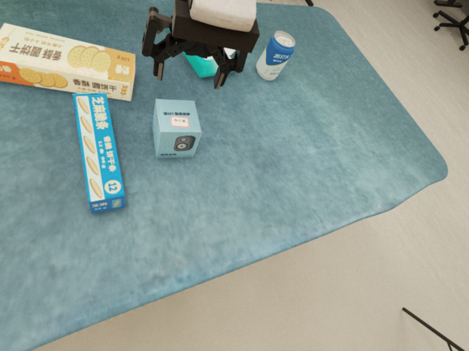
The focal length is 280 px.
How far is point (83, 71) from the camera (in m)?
0.512
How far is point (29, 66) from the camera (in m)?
0.483
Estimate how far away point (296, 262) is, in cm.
134.3
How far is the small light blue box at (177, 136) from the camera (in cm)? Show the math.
True size: about 10.7 cm
Endpoints: (177, 100), (177, 157)
Size in the image = 157 - 100 = 57 px
Depth = focal length * true size / size in the image = 280 * 10.7 / 57 = 52.6 cm
